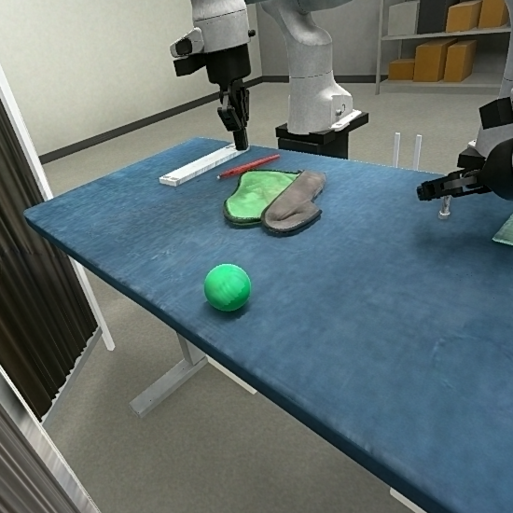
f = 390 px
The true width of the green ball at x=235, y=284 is 0.061 meters.
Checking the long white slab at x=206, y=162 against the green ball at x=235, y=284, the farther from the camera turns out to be the long white slab.
